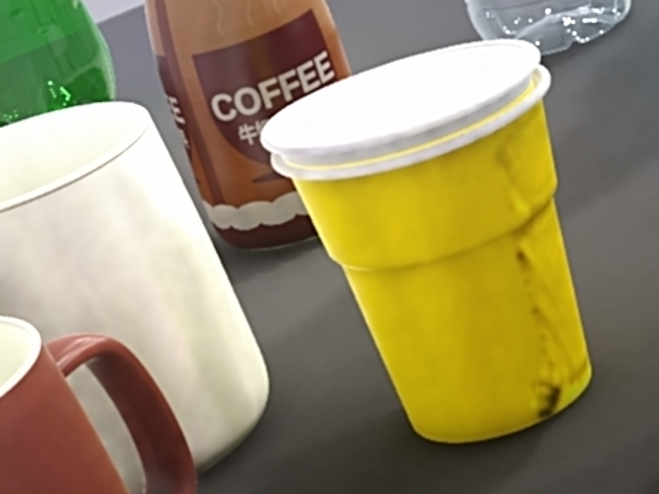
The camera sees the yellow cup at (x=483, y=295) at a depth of 67.6 centimeters.
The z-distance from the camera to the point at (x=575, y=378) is 69.7 centimeters.
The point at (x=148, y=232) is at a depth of 71.9 centimeters.
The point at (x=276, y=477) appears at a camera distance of 71.5 centimeters.
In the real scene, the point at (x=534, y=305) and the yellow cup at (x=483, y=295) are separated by 1.5 centimeters, point to point.
